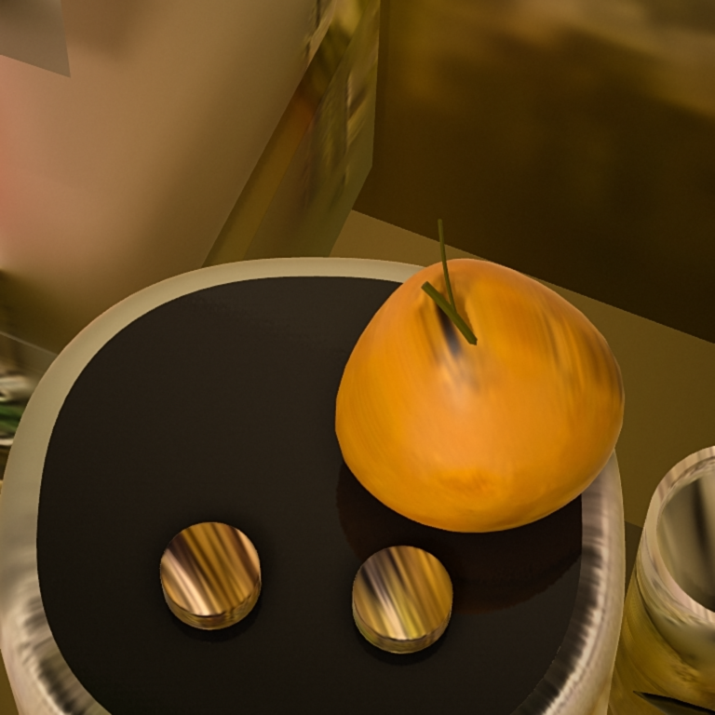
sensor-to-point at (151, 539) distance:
29.1in
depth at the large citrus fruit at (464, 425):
26.7in
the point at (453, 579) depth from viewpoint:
28.8in
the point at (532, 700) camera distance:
28.0in
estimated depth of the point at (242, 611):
28.3in
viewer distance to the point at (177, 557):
28.3in
